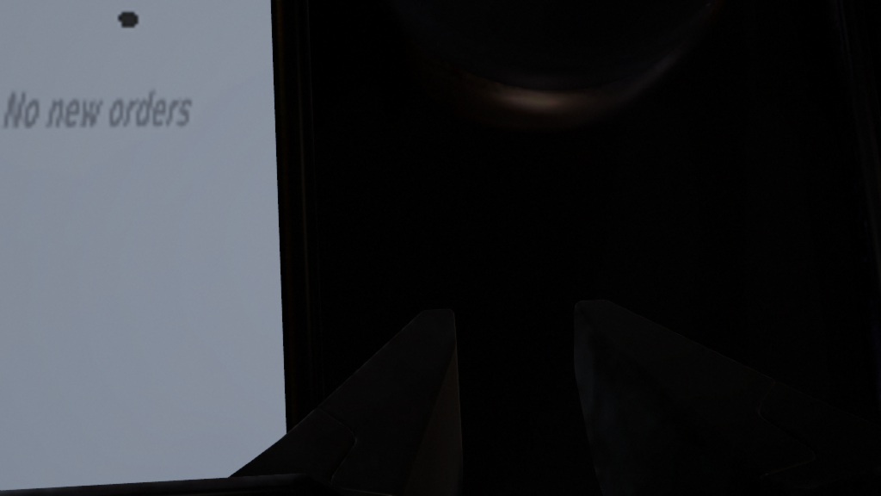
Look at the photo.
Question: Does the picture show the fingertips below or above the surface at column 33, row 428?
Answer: Above

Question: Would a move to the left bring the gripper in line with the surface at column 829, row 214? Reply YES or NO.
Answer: NO

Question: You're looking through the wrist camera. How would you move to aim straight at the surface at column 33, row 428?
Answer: Left: 3.3 inches, down: 1.3 inches

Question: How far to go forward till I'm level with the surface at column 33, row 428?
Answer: 1.3 inches

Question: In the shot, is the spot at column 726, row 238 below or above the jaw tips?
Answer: Above

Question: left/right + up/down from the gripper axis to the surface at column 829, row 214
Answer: Right: 3.5 inches, down: 0.7 inches

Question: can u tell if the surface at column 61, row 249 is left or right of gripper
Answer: Left

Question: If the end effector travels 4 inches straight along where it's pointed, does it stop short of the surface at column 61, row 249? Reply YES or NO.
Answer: NO

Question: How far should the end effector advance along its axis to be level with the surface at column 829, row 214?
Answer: 3.9 inches

